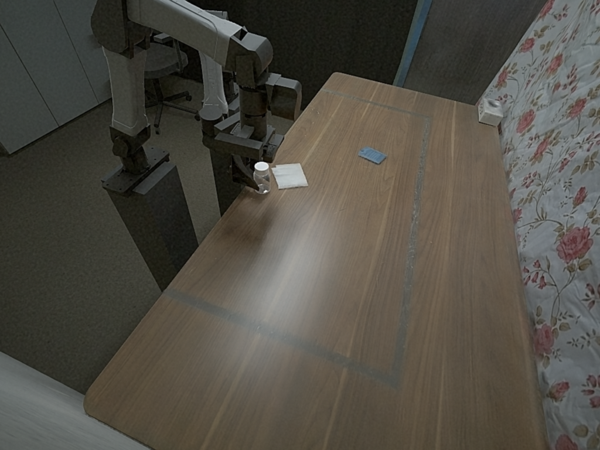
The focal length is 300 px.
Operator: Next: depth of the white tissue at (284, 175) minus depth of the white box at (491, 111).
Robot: -0.29 meters
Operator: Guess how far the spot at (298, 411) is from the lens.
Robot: 0.50 meters
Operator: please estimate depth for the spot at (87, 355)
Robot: 1.32 meters
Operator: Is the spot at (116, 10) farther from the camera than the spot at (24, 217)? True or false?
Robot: False
